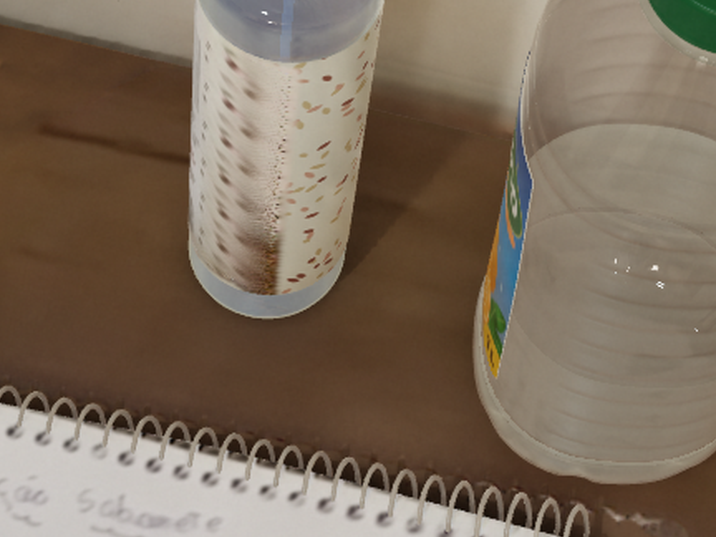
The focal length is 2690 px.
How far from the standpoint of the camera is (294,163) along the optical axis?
705mm

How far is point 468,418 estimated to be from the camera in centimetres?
78.4

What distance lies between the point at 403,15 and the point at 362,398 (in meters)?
0.116

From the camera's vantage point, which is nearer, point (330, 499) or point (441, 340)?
point (330, 499)

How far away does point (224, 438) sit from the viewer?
2.551ft

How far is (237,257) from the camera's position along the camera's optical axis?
2.488 feet

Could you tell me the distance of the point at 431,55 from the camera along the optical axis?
82.4 centimetres

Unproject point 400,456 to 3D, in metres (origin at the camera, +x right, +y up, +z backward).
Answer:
(0.012, -0.054, -0.778)

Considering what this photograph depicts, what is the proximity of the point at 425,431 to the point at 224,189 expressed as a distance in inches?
4.08

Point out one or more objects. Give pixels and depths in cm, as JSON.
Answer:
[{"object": "large clear bottle", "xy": [609, 171], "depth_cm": 61.5}, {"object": "spray bottle", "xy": [297, 45], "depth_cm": 65.1}]

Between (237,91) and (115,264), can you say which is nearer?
(237,91)

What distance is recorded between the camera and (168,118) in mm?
823

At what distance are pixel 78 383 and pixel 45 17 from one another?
0.138m

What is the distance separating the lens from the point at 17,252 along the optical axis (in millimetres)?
800

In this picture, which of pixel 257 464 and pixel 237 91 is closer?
pixel 237 91

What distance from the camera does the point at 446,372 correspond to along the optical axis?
2.593 feet

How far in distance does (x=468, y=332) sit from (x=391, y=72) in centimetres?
9.3

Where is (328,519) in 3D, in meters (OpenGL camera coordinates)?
(-0.008, -0.069, -0.742)
